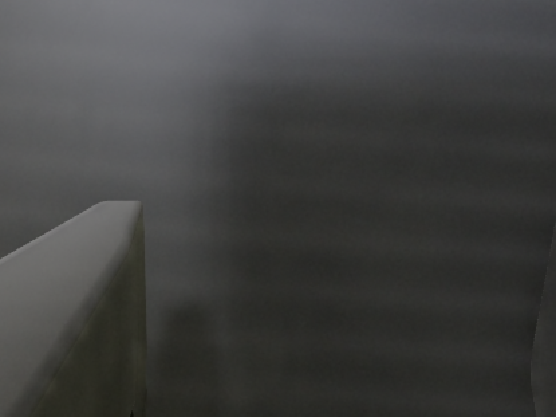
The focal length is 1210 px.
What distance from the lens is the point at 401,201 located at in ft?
0.436

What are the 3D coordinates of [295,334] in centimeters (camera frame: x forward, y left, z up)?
(13.3, -0.2, -1.4)

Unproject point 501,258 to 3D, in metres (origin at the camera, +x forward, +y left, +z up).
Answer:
(0.134, -0.024, -0.005)

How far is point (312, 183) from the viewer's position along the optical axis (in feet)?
0.434

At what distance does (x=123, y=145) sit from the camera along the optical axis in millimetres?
131

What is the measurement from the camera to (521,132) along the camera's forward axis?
5.24 inches

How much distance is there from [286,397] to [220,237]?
0.063 feet

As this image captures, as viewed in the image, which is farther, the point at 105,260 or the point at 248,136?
the point at 248,136

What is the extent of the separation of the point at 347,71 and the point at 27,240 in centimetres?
3.9

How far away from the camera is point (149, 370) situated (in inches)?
5.23

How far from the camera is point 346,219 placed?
13.3 centimetres

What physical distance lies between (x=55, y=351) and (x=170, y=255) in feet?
0.304

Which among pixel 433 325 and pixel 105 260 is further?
pixel 433 325

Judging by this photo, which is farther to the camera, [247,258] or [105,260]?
[247,258]

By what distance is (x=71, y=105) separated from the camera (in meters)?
0.130

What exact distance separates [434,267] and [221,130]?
28mm

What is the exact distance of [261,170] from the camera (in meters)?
0.132

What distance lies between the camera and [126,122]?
13.1 centimetres

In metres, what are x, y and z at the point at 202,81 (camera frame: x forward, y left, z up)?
(0.131, 0.008, 0.014)

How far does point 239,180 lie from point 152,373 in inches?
0.92

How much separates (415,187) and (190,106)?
26 mm
